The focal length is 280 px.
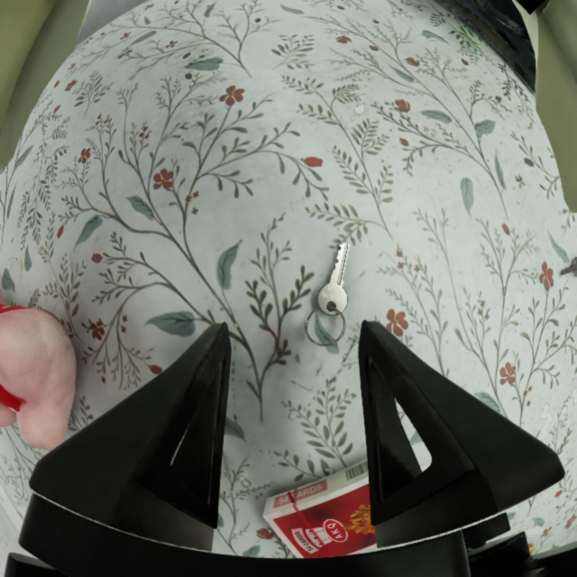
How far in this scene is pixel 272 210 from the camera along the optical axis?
0.501 feet

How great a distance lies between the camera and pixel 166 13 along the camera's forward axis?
0.591 feet

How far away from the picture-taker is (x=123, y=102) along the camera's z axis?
0.556 ft

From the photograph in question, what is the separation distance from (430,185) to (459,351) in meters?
0.099

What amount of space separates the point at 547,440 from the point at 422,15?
0.386 m

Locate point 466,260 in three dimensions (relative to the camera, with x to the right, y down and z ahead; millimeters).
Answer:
(104, -17, 143)

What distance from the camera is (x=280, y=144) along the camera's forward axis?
156mm

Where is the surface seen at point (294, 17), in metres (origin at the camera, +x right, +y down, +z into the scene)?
(0.005, -0.236, 0.167)

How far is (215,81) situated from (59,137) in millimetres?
157

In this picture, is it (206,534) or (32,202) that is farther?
(32,202)

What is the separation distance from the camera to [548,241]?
0.140 meters

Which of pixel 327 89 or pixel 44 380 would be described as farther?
pixel 327 89

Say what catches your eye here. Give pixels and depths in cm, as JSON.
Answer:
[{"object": "silver key", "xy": [335, 296], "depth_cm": 14.3}]

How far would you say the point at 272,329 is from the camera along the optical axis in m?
0.147

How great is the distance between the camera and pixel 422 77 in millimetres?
155

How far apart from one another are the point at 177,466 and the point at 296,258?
0.370ft

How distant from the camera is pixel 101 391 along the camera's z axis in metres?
0.151

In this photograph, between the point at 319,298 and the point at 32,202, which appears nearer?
the point at 319,298
